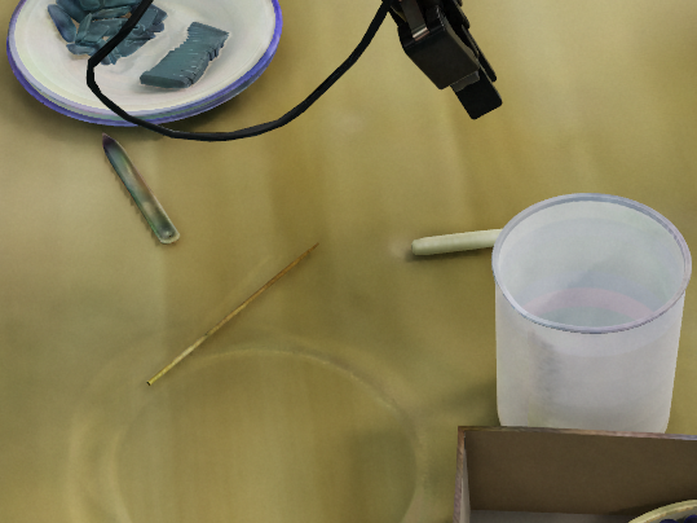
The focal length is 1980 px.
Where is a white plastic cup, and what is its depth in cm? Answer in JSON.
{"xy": [622, 310], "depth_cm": 124.1}
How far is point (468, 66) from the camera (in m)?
1.144
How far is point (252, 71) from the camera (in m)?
1.471
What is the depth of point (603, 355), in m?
1.125
